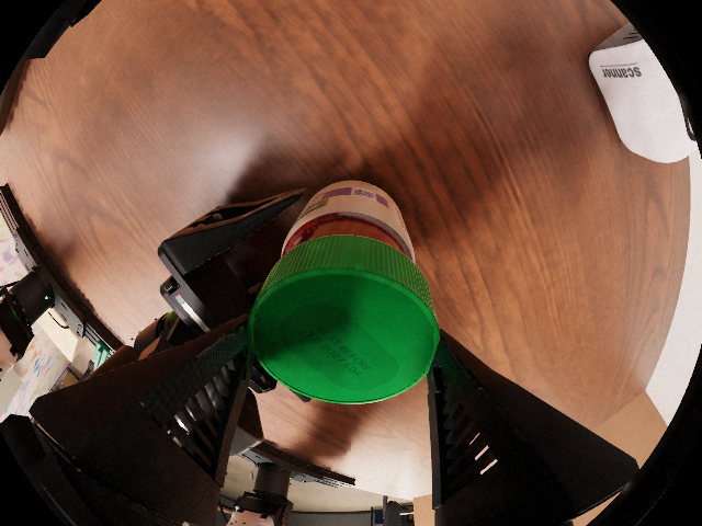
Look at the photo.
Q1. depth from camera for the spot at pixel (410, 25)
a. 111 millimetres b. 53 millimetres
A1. a

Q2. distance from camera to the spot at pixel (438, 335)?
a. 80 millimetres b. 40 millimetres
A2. a

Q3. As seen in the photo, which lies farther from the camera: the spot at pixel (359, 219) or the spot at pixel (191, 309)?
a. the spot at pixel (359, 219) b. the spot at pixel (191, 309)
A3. b

